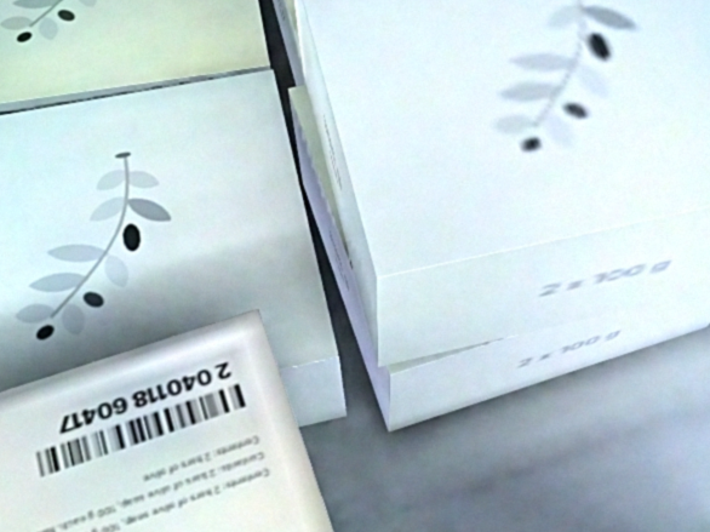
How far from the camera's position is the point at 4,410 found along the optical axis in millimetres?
152

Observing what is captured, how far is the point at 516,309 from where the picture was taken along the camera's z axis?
18.4 centimetres

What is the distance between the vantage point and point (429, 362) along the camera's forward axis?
0.196m

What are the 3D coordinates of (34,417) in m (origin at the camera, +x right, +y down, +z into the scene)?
(-0.055, 0.026, 0.151)

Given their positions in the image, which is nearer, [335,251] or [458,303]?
[458,303]

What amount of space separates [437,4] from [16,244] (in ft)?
0.383

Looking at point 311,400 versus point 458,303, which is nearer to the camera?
point 458,303

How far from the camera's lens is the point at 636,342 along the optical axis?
23.8 cm

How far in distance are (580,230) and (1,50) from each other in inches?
6.75

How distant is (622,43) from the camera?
17.8cm

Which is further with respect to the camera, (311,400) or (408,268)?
(311,400)

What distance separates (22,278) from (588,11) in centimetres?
14.5

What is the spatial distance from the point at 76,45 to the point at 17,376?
97 millimetres

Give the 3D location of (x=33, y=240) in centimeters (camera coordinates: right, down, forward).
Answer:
(-7.8, -0.6, 21.5)

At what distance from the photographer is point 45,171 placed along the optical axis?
22.4cm

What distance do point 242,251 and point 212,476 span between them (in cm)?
7.7

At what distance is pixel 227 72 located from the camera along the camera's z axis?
0.238 metres

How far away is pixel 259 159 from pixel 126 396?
89mm

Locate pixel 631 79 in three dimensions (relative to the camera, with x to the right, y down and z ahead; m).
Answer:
(0.058, -0.039, 0.174)

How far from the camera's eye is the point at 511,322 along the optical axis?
0.190 m

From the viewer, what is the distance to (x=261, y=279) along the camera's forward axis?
208mm
